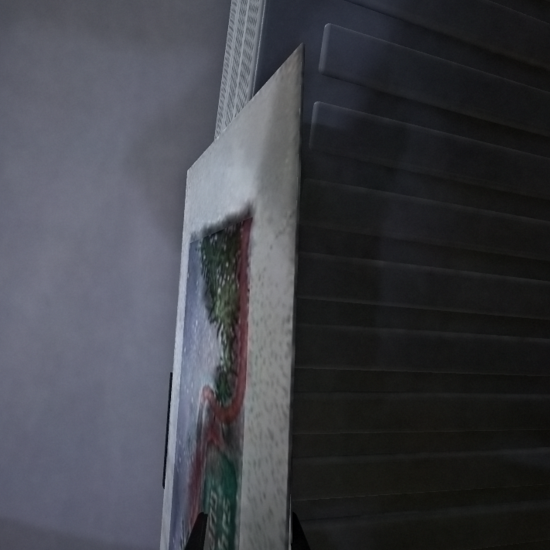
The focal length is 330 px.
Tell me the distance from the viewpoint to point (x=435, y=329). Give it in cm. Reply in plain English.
Point (x=435, y=329) sits 18.4 centimeters from the camera.

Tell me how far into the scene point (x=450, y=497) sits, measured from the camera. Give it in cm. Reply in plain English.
Point (x=450, y=497) lies at roughly 20.5 centimeters from the camera.

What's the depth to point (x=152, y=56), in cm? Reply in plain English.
The estimated depth of point (x=152, y=56) from the camera is 22.1 centimeters.

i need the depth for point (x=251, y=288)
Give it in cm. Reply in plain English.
The estimated depth of point (x=251, y=288) from the camera is 11.7 centimeters.

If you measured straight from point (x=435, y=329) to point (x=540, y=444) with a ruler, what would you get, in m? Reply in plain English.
The real-world distance between point (x=435, y=329) and point (x=540, y=444) is approximately 0.111 meters.

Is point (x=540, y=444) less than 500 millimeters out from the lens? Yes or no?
Yes

